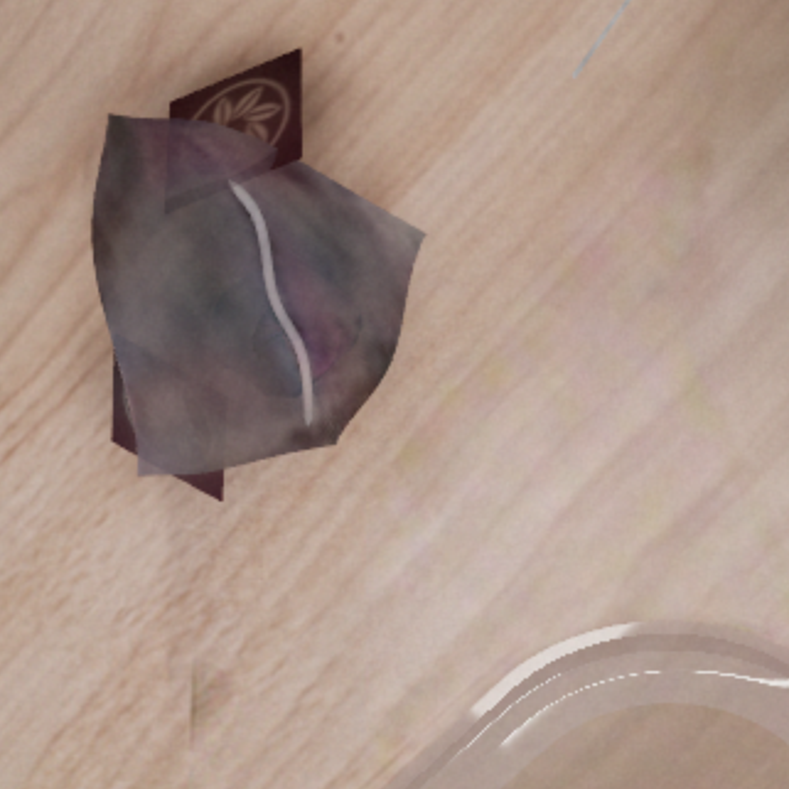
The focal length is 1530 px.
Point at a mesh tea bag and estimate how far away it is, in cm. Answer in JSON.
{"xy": [249, 313], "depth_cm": 21.1}
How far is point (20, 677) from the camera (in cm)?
27.4
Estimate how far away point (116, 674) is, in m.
0.273
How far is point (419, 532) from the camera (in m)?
0.257
